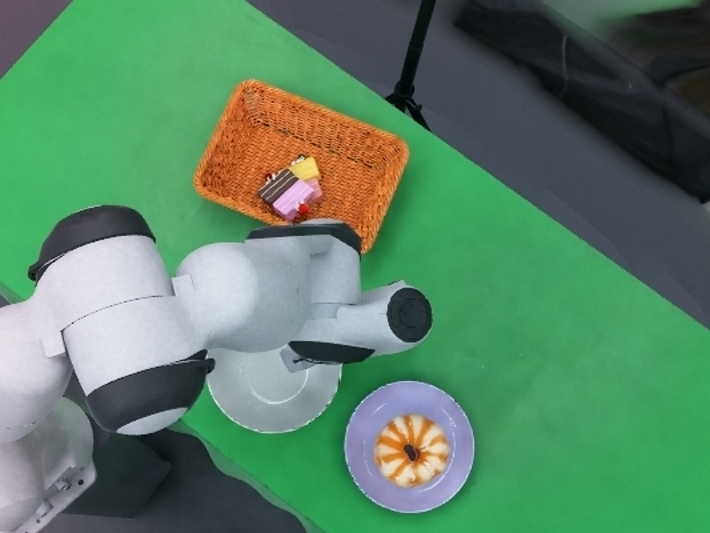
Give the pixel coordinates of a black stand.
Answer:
(426, 7)

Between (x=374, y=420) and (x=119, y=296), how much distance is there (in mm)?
780

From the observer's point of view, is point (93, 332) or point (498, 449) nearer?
point (93, 332)

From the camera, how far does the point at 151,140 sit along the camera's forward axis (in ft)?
5.70

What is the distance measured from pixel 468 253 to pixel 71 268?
89.8 centimetres

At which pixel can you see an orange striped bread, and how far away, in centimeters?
(388, 443), 154.9 centimeters

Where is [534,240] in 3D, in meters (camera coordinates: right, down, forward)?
(0.299, -0.043, 1.736)

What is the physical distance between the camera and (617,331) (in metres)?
1.71

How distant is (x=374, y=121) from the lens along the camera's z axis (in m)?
1.77

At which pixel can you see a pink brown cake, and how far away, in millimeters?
[284, 191], 1687 millimeters

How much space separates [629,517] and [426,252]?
0.53 m

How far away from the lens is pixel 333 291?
50.70 inches

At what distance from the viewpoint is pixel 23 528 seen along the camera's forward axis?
4.845 ft

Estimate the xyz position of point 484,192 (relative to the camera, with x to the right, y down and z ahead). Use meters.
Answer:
(0.217, -0.124, 1.751)

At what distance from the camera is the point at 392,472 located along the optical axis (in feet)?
5.06

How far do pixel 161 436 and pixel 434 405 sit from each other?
0.91 meters

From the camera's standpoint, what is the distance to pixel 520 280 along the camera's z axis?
1.72 meters

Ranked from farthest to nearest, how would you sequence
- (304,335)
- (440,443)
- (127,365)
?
(440,443) → (304,335) → (127,365)

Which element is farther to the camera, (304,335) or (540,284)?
(540,284)

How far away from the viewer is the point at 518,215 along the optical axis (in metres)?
1.75
